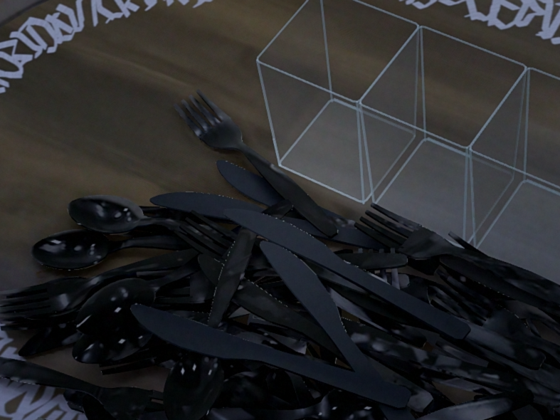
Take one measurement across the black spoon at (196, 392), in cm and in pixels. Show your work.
Actual size ≈ 3.2 cm
Opposite edges: (165, 382), (217, 400)
Size in pixels = √((217 − 165)² + (400 − 382)²) = 55 px
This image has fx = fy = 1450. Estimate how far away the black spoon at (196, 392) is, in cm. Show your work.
Depth = focal length × actual size / size in pixels = 1450 × 3.2 / 55 = 84.4 cm
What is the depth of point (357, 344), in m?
0.820
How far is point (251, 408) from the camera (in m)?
0.805
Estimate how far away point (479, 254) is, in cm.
86.2
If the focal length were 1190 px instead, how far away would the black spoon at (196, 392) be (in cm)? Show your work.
Depth = focal length × actual size / size in pixels = 1190 × 3.2 / 55 = 69.2 cm
